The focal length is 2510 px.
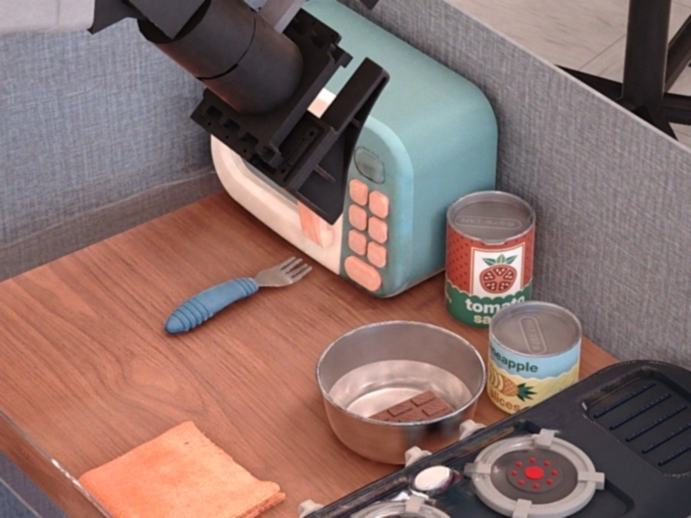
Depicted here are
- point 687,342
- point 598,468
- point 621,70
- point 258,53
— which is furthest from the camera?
point 621,70

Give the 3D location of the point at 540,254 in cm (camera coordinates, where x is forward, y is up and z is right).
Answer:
(189.3, 0.3, 14.7)

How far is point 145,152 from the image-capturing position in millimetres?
2020

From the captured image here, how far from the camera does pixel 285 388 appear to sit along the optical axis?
5.962 feet

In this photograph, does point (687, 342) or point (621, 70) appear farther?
point (621, 70)

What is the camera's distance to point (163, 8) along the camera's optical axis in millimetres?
1490

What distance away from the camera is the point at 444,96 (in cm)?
185.6

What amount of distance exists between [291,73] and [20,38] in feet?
1.261

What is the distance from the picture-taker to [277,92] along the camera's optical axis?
5.226 ft

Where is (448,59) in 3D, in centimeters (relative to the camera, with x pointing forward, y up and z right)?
(189.8, 15.1, 7.8)

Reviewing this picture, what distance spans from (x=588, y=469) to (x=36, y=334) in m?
0.447

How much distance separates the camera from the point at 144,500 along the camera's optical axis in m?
1.700

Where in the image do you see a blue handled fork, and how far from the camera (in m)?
(187, 318), 1.865 m

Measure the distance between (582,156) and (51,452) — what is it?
1.420ft

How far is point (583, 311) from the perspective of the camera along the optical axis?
1.874 metres

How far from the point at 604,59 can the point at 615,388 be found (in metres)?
1.888

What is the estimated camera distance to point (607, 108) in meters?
1.762
